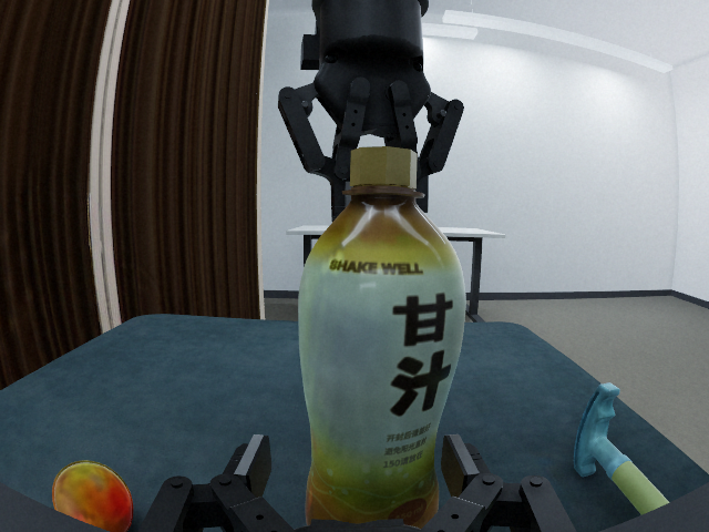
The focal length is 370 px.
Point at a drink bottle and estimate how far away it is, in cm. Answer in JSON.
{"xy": [374, 368], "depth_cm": 12.0}
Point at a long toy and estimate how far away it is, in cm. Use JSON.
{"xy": [585, 459], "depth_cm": 20.9}
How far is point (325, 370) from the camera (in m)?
0.128
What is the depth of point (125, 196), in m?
0.658
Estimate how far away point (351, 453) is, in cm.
13.2
